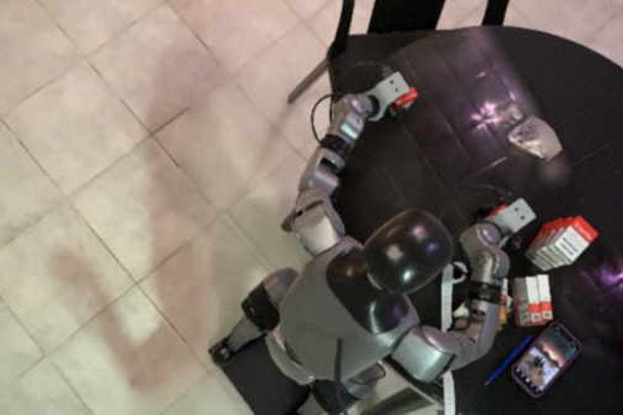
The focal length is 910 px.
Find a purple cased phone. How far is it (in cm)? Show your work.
Location: (560, 353)
Opposite edges: (529, 345), (560, 373)
Size in the image = √((560 - 529)² + (373 - 345)²) = 42 px
True size ≈ 8.4 cm
Depth = focal length · true size / size in the image = 910 · 8.4 / 42 = 182.0 cm
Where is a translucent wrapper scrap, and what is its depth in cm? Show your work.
Location: (529, 133)
Opposite edges: (522, 123), (549, 159)
Size in the image = √((549 - 522)² + (159 - 123)²) = 45 px
True size ≈ 10.0 cm
Depth = focal length · true size / size in the image = 910 · 10.0 / 45 = 202.2 cm
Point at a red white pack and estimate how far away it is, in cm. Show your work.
Location: (546, 312)
Opposite edges: (542, 274), (544, 321)
Size in the image = √((544 - 542)² + (321 - 274)²) = 47 px
True size ≈ 9.6 cm
Depth = focal length · true size / size in the image = 910 · 9.6 / 47 = 185.9 cm
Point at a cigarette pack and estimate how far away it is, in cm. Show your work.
Location: (583, 236)
Opposite edges: (558, 256), (588, 224)
Size in the image = √((588 - 558)² + (256 - 224)²) = 44 px
True size ≈ 9.5 cm
Depth = focal length · true size / size in the image = 910 · 9.5 / 44 = 196.5 cm
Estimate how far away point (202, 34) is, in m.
2.896
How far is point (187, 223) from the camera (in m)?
2.679
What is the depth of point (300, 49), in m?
2.932
